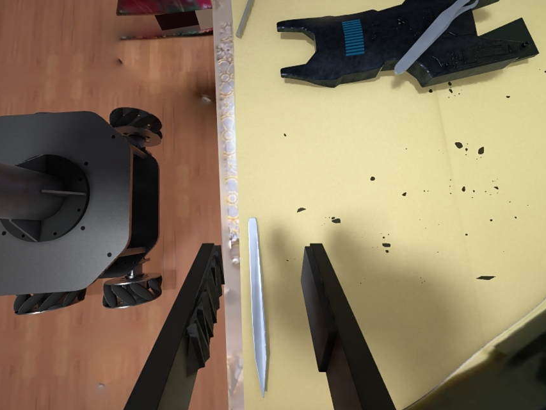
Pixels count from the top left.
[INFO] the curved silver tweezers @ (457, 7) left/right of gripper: right
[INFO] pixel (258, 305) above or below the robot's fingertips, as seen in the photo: below
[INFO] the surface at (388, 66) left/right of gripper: right
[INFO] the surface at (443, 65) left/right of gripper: right
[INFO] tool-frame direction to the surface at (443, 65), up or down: up
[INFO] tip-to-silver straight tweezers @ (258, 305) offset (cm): left by 0 / down by 8 / forward by 3
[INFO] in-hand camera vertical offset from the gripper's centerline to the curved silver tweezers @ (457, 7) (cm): up by 15
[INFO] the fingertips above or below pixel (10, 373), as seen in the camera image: above
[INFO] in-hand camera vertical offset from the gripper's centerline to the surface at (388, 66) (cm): up by 11
